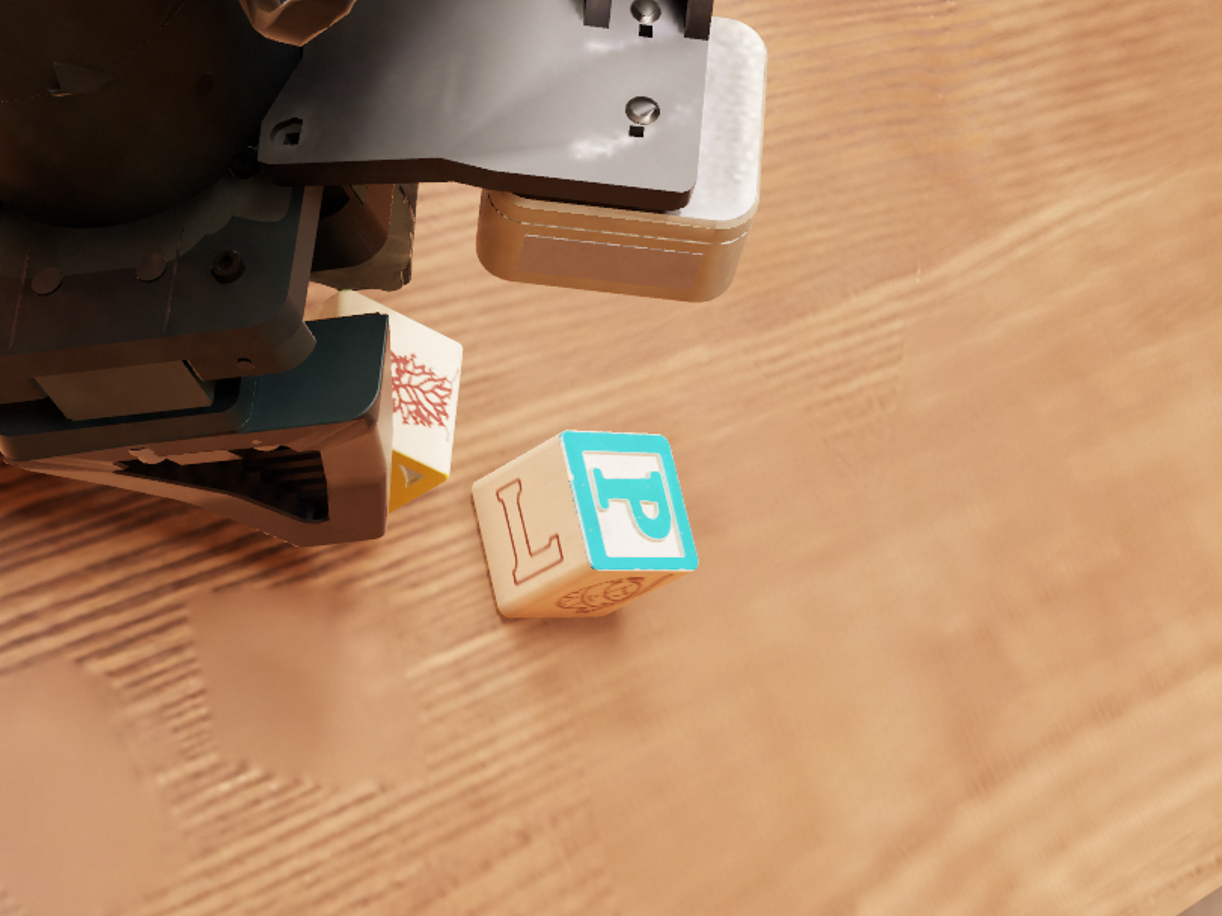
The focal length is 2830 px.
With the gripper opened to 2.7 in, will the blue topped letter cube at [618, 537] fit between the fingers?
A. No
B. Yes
B. Yes
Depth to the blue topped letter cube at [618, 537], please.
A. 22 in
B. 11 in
A. 22 in
